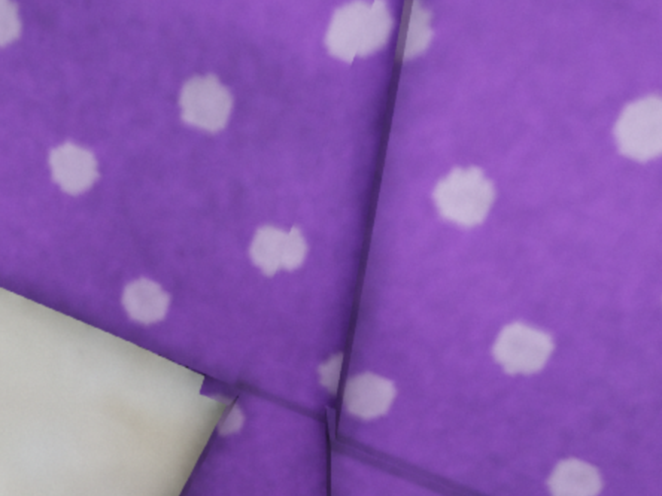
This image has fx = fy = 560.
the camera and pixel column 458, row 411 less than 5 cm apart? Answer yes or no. no
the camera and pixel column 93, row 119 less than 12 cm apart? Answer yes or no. yes
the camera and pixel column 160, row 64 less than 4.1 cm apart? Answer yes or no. no
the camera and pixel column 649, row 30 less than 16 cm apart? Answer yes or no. yes
